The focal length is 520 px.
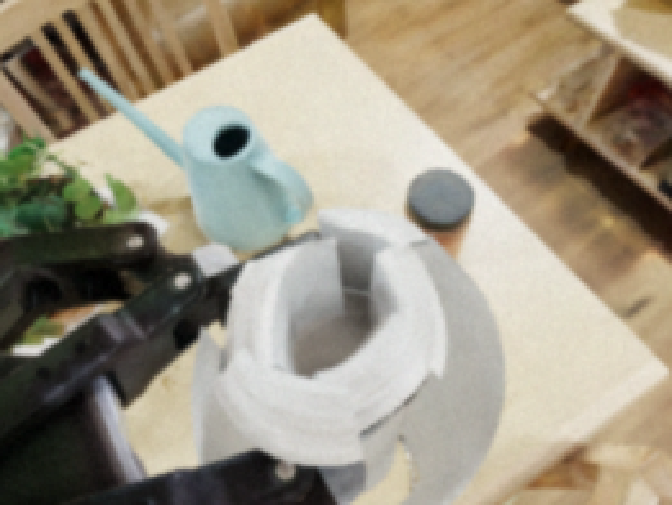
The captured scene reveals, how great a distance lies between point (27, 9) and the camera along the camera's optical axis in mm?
833

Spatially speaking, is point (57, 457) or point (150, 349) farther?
point (150, 349)

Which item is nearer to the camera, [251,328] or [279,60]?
[251,328]

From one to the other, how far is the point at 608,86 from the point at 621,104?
0.168 m

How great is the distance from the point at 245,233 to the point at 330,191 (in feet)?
0.470

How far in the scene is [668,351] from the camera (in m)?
1.353

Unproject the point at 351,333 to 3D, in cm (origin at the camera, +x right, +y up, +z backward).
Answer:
(0.4, -2.9, -20.0)

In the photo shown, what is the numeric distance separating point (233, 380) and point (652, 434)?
1.410 m

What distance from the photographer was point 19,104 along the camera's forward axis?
91.0 centimetres

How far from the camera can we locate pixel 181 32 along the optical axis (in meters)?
1.374

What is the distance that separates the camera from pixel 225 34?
3.464 ft

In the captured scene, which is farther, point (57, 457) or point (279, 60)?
point (279, 60)

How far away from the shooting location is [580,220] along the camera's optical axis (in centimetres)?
151.1

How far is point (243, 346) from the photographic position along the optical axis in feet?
0.409

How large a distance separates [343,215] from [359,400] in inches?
1.86

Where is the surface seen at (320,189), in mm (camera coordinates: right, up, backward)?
(-27, 94, -740)

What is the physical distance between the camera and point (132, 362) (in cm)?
13.3
